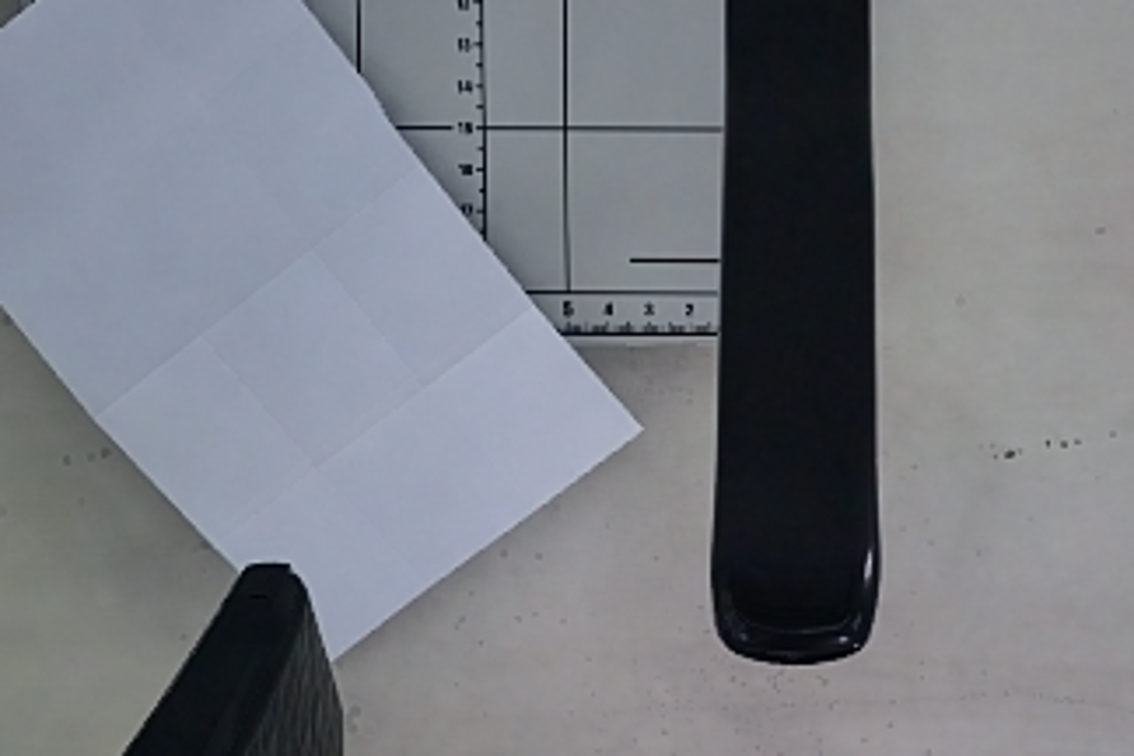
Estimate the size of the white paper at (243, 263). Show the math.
True span ~ 17.2 cm
Opposite edges: (32, 3), (476, 552)
Apparent span = sqrt((476 - 32)**2 + (552 - 3)**2) = 706 px
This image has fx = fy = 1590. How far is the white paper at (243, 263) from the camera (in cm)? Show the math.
Distance = focal length * true span / apparent span = 1590 * 17.2 / 706 = 38.7 cm
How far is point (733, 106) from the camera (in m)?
0.196
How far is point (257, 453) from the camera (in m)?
0.398
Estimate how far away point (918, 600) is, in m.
0.435
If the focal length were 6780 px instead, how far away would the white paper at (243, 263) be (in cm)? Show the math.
Distance = focal length * true span / apparent span = 6780 * 17.2 / 706 = 165.2 cm
